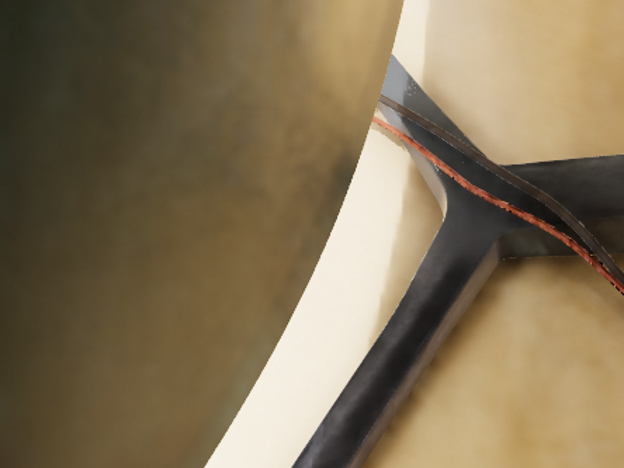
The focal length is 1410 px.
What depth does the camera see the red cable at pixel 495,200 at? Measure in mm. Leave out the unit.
630
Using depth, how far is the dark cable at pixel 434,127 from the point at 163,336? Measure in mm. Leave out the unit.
356
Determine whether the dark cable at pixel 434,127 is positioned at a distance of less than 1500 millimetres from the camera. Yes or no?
yes
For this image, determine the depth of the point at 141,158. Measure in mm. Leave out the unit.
302
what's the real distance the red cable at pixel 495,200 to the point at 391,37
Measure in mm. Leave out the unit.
119
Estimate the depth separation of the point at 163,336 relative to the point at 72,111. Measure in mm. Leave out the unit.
81
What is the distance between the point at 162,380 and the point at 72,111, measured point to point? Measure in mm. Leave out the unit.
108
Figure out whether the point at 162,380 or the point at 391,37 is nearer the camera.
point at 162,380
